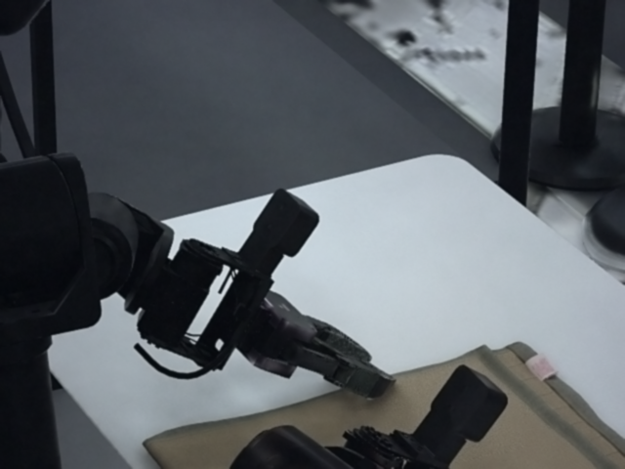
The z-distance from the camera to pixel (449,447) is 197 cm.
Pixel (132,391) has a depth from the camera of 237 cm.
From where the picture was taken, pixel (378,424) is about 231 cm away.
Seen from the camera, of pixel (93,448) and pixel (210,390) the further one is pixel (93,448).
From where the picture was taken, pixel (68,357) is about 242 cm away.
